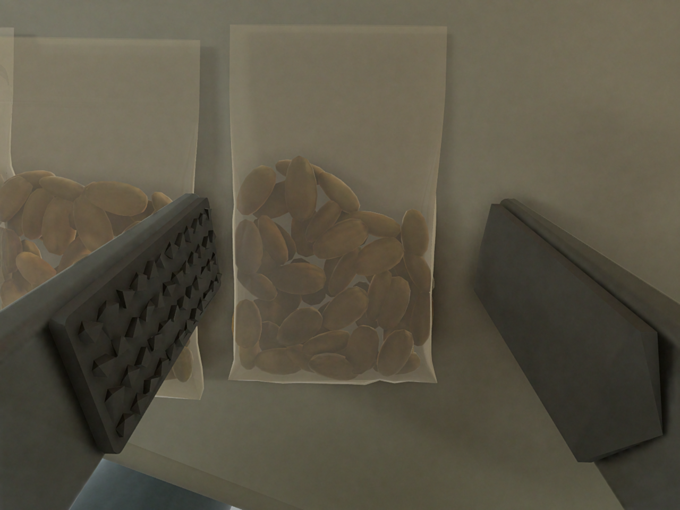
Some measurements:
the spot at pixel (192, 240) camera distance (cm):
8
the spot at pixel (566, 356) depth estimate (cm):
6
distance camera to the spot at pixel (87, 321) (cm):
5
